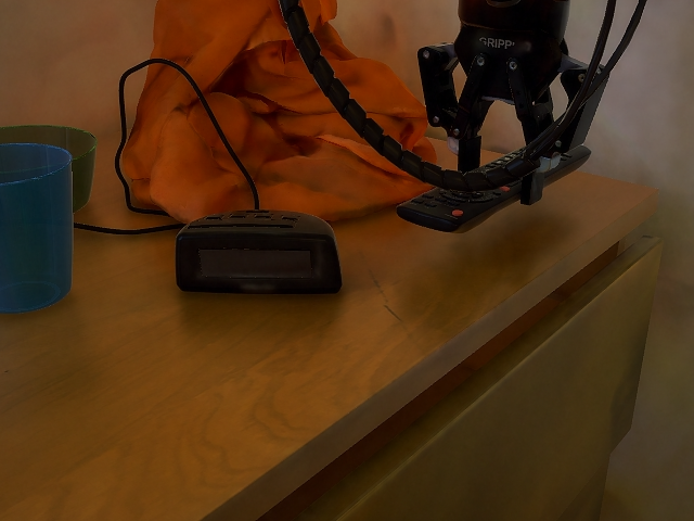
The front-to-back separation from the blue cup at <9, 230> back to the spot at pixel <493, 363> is 8 centimetres.
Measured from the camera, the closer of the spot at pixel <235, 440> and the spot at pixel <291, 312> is the spot at pixel <235, 440>.
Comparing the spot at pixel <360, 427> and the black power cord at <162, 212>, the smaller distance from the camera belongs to the spot at pixel <360, 427>.
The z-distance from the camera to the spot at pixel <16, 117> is 80 centimetres.
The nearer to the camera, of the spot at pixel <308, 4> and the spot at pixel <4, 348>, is the spot at pixel <4, 348>.
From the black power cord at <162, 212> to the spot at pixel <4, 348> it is 20 centimetres.
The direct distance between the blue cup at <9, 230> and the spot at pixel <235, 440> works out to 18 centimetres.
